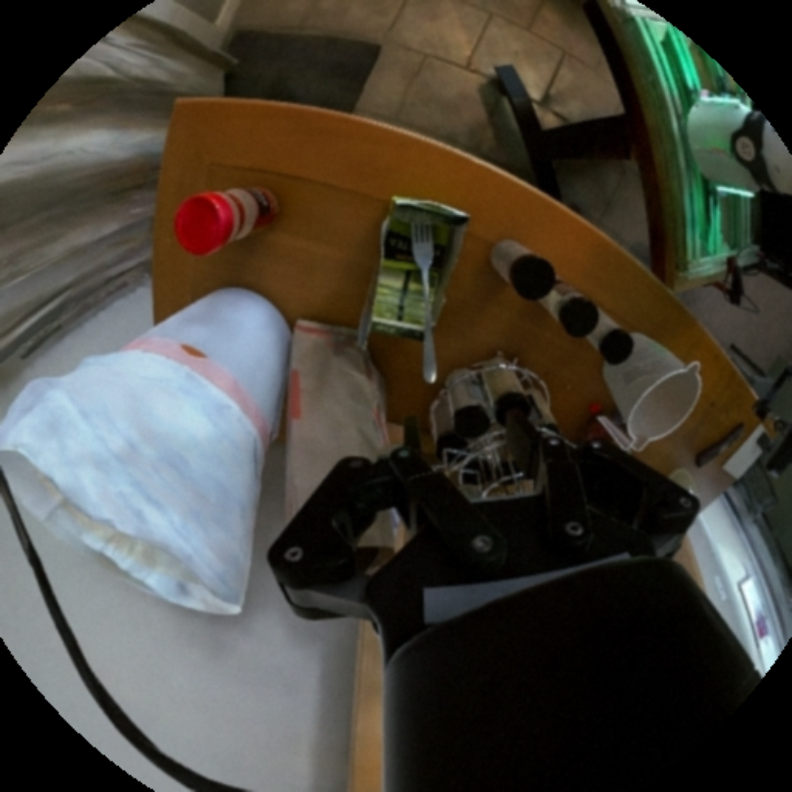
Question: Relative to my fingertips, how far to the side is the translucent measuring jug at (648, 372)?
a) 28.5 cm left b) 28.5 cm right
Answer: b) 28.5 cm right

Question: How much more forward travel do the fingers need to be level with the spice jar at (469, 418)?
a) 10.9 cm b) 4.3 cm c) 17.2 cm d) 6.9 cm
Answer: c) 17.2 cm

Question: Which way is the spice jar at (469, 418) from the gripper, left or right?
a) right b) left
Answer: a) right

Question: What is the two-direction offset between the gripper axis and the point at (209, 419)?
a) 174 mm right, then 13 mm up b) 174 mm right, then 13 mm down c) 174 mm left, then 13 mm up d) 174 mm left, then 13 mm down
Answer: d) 174 mm left, then 13 mm down

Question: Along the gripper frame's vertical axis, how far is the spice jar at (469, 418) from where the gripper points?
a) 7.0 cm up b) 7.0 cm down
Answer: b) 7.0 cm down

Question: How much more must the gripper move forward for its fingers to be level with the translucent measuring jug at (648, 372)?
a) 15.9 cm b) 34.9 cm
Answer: a) 15.9 cm

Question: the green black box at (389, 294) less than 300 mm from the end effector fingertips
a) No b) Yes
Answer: b) Yes

